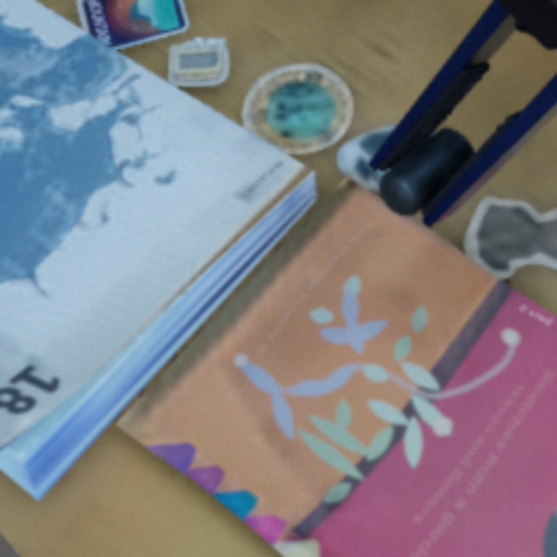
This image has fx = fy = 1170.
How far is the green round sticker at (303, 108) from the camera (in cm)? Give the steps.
Actual size ≈ 6.1 cm
Edges: (243, 108), (353, 108)
Size in pixels = 353 - 243 = 110 px
Depth = focal length · actual size / size in pixels = 1170 · 6.1 / 110 = 64.9 cm
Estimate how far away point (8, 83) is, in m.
0.635
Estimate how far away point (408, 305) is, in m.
0.564
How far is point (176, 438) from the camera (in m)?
0.539
